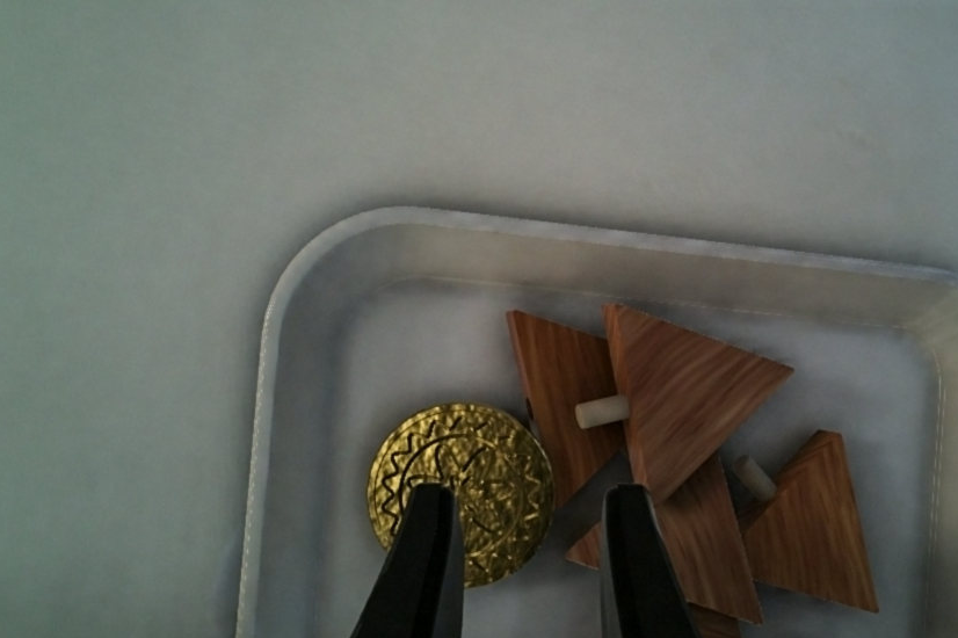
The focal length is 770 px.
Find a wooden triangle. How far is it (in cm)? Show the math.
Location: (677, 375)
Edges: (603, 318), (725, 440)
Size in pixels = √((725 - 603)² + (440 - 318)²) = 173 px
Real size ≈ 3.7 cm
Distance from the camera = focal length · real size / size in pixels = 770 · 3.7 / 173 = 16.5 cm
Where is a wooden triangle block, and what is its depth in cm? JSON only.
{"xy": [782, 548], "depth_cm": 17.5}
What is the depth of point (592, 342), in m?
0.165
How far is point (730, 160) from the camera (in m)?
0.186
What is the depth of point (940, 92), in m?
0.200
